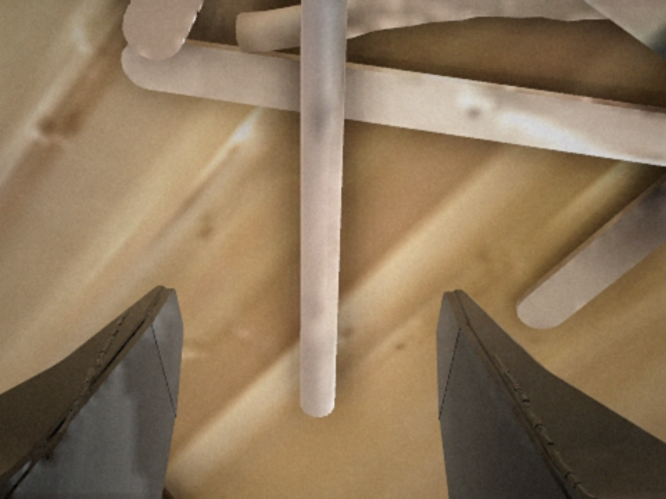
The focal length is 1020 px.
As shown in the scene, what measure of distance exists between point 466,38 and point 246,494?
12.2 cm

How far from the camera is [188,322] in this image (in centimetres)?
20.6

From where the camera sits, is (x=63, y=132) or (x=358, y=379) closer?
(x=63, y=132)

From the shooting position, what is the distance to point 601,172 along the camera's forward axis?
0.179 metres

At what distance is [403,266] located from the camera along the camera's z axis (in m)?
0.194

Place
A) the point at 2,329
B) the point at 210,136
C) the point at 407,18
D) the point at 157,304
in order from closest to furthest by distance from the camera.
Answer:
the point at 157,304 → the point at 407,18 → the point at 210,136 → the point at 2,329

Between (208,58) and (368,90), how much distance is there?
0.088ft

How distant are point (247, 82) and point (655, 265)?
83 mm

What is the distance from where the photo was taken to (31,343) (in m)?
0.213

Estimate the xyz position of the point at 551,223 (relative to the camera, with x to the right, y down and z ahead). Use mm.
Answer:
(40, -5, 186)

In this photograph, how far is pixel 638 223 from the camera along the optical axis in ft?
0.587

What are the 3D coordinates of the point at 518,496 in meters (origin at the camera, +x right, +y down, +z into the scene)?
(0.017, 0.023, 0.096)

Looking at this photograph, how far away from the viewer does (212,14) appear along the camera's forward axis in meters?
0.167

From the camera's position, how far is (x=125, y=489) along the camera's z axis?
0.117 meters

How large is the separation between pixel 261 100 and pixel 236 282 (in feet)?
0.140

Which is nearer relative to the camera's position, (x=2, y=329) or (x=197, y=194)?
(x=197, y=194)

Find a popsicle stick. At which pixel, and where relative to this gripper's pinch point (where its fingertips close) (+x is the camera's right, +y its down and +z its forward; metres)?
(454, 107), offset (0.024, -0.027, 0.023)

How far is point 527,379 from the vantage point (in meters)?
0.106
